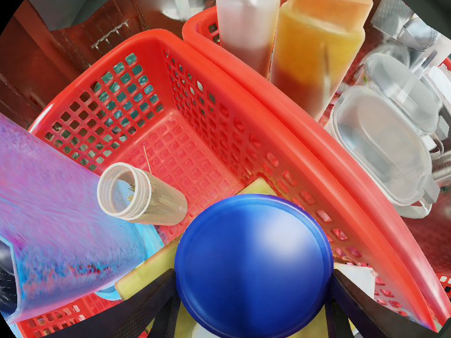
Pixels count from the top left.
- how to center the jaws on the toothpick jar at (159,197)? left or right, up or down, how much
Report lengths in centimeters. Format: JSON Count right and up as positive.
- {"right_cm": -6.6, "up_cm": 2.1}
- Sideways, where's the clear spice jar at (377,74) compared to the fingertips? Report lengths in centimeters. Format: JSON Use signs: + is right.
- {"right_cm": 11.0}
- For this image, determine the depth of the toothpick jar at (159,197). Report lengths in centimeters. Format: JSON
- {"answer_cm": 12.8}
- How far forward must the end effector still travel before its fingertips come level with the clear spice jar at (377,74)? Report lengths in centimeters. Format: JSON
- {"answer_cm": 9.6}
